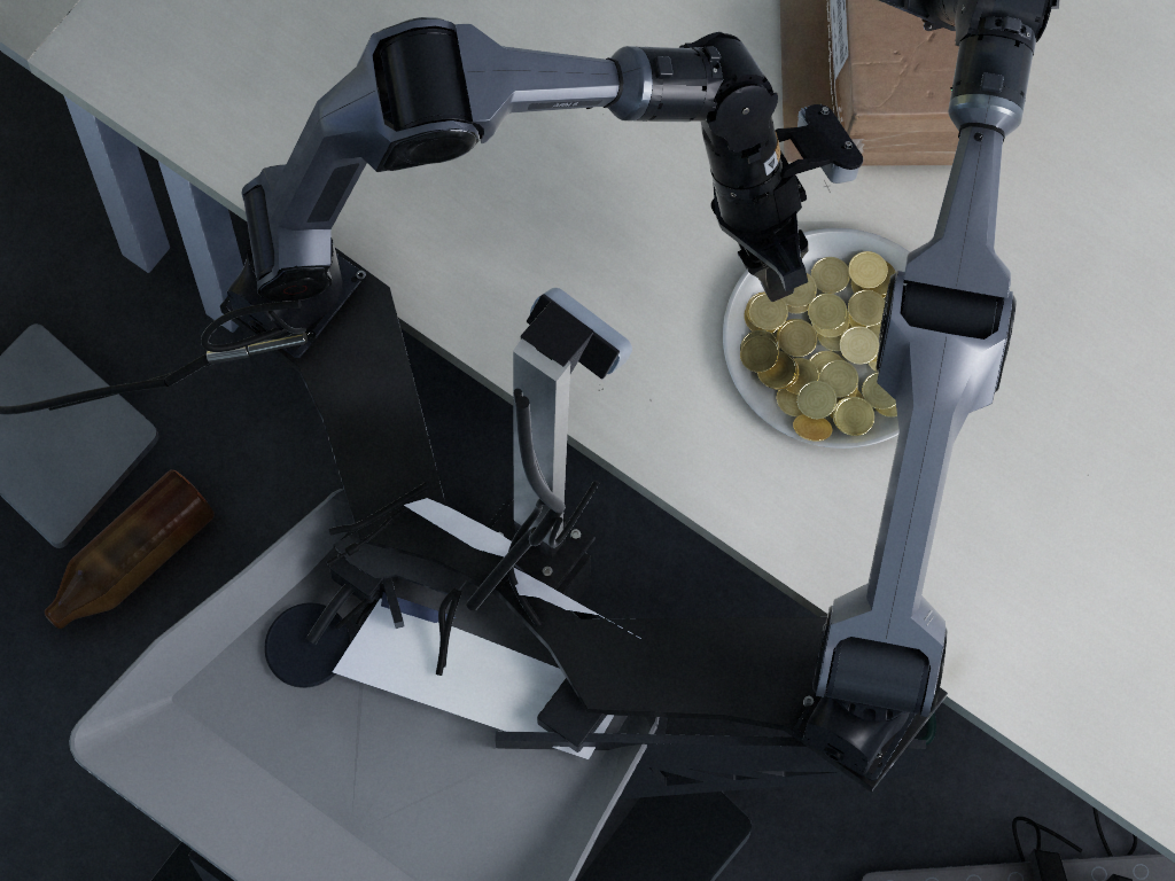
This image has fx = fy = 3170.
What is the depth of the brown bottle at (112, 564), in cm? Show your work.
Physical size ~ 20.9 cm
Edges: (50, 622), (196, 489)
Size in pixels = sqrt((196 - 50)**2 + (622 - 489)**2) = 197 px
Distance from the camera = focal length * physical size / size in pixels = 3170 * 20.9 / 197 = 336.3 cm
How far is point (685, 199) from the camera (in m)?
2.784
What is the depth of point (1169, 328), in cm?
275.0
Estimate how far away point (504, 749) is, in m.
2.657
